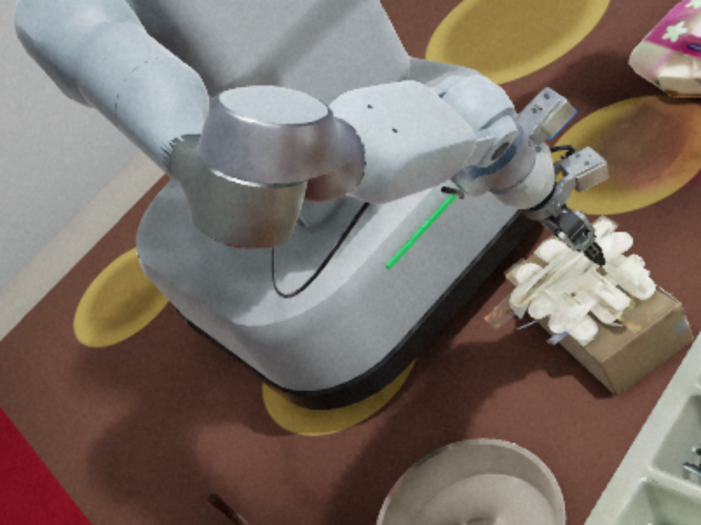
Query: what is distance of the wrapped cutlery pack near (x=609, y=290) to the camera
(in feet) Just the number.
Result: 3.8
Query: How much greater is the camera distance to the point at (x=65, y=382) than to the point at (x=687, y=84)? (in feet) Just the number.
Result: 1.1
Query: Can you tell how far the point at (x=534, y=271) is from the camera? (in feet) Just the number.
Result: 4.1
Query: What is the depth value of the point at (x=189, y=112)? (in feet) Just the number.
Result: 2.5
